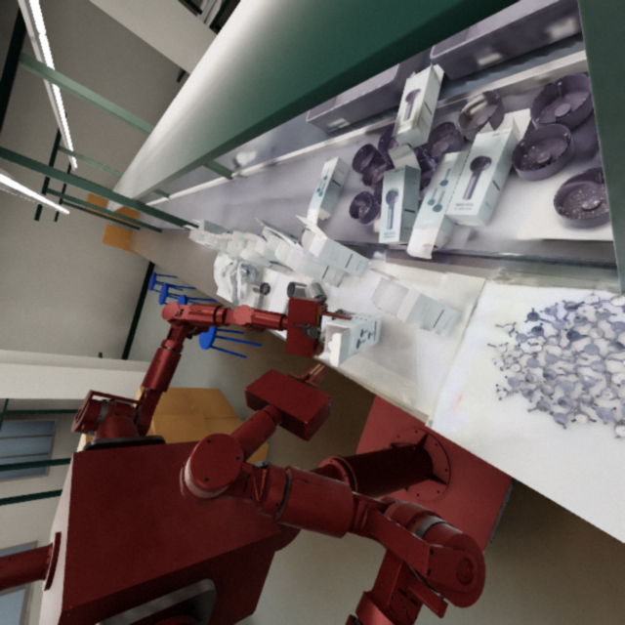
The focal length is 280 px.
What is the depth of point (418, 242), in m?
0.678
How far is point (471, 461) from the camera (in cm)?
99.0
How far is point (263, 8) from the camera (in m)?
0.481
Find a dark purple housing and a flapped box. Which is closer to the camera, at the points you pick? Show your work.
Dark purple housing: at (535, 158), depth ~ 56.8 cm
Flapped box: at (430, 211), depth ~ 66.6 cm
Compare the depths: 56.8 < 66.6
Closer to the camera: dark purple housing
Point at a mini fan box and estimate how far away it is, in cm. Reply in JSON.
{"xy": [299, 259], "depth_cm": 79.0}
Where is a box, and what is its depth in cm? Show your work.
Pixel: (417, 92)
Edges: (401, 100), (435, 108)
Apparent size = sqrt((435 - 401)**2 + (108 - 100)**2) = 35 px
True size ~ 9.1 cm
Depth = focal length * true size / apparent size = 280 * 9.1 / 35 = 72.8 cm
